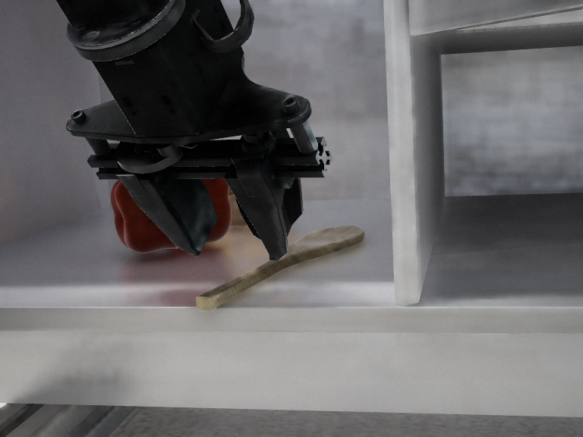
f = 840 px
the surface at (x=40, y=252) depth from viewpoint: 45.5 cm
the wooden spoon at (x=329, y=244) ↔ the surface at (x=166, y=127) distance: 13.7 cm
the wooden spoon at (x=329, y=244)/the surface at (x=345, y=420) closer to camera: the wooden spoon at (x=329, y=244)
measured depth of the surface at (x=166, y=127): 29.1 cm
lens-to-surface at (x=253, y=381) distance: 42.4 cm
